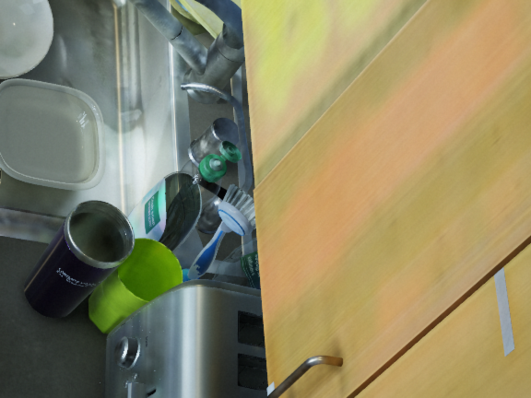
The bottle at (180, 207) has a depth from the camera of 9 ft.
